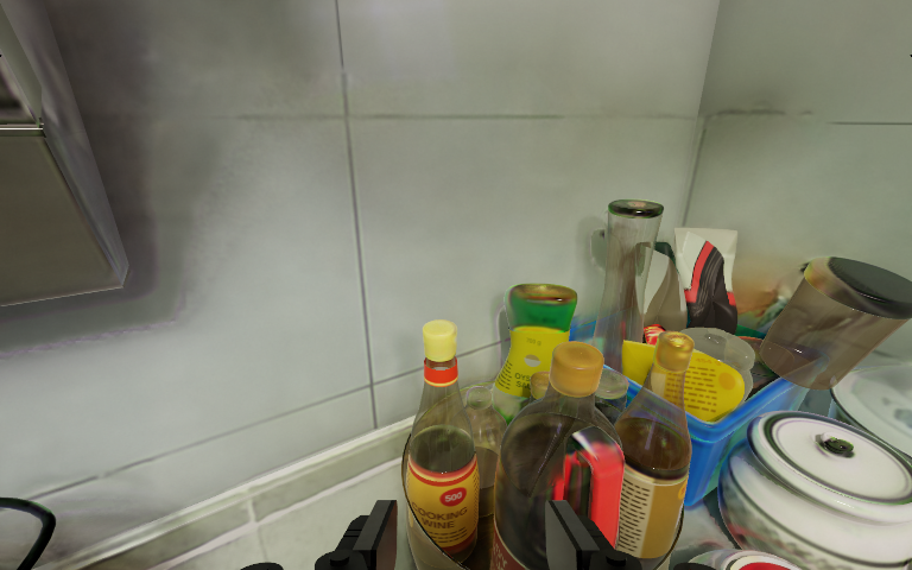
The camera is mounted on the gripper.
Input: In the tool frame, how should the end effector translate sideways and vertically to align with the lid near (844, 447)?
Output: 14.1 inches to the right; 1.5 inches down
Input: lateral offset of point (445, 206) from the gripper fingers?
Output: 0.7 inches to the left
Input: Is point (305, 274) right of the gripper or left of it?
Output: Left
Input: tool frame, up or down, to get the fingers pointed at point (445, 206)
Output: Up
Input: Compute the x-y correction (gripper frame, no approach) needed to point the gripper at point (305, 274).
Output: 6.2 inches to the left; 5.0 inches up
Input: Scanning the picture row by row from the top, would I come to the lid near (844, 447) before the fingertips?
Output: Yes
